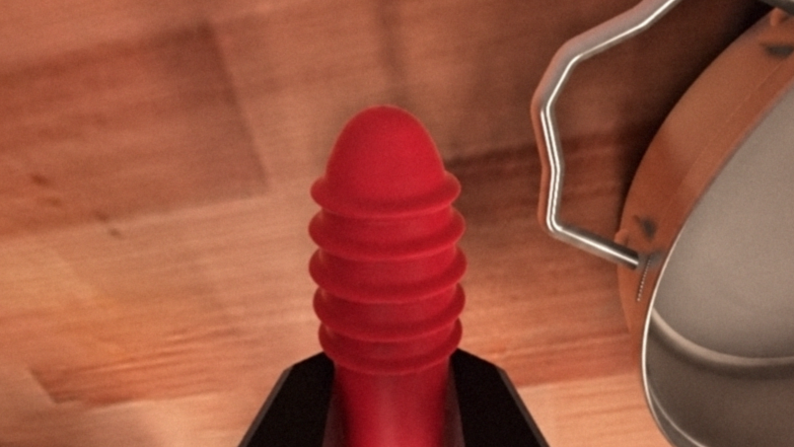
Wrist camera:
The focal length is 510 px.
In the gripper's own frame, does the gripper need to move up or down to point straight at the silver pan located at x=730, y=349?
down
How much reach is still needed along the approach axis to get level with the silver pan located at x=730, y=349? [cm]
3.0 cm
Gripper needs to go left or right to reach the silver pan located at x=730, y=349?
right
